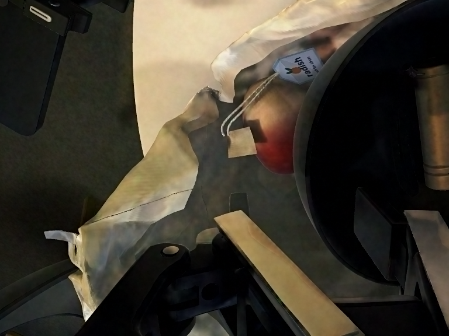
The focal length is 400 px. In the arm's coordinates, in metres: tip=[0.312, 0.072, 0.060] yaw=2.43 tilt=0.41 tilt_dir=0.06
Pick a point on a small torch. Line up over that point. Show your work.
Small torch: at (437, 170)
Where the gripper would land: (308, 161)
Error right in the picture ≈ 0.081 m
Error up in the picture ≈ -0.046 m
Picture right, in the arm's axes = (cos(yaw), sin(yaw)) = (cos(2.43), sin(2.43)) = (-0.757, 0.653)
Picture up, in the arm's axes = (-sin(yaw), cos(yaw)) = (-0.653, -0.757)
Move = error right × picture right + error up × picture up = 0.081 × (-0.757, 0.653) + (-0.046) × (-0.653, -0.757) = (-0.031, 0.088) m
Target = tip + move = (0.312, 0.072) + (-0.031, 0.088) = (0.281, 0.160) m
Distance to move = √((-0.031)² + 0.088²) = 0.093 m
Lined up before moving (within 0.02 m)? 0.093 ≥ 0.02, so no
